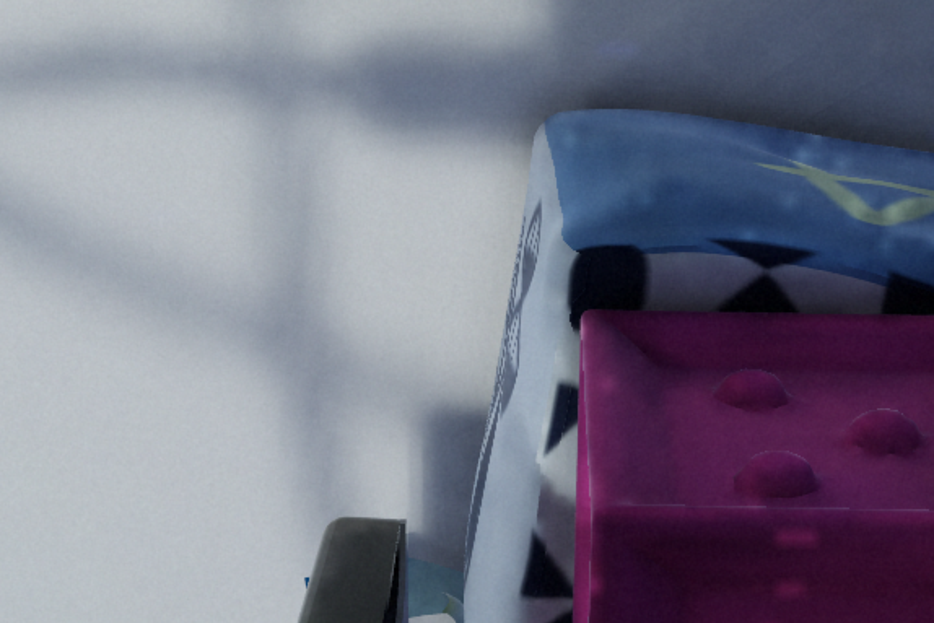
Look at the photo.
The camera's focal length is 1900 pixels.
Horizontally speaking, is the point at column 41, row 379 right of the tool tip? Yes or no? no
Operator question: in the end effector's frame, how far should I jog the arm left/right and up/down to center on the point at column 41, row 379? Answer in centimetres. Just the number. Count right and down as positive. (-10.4, 2.5)
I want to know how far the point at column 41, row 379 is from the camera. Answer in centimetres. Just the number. 28.6
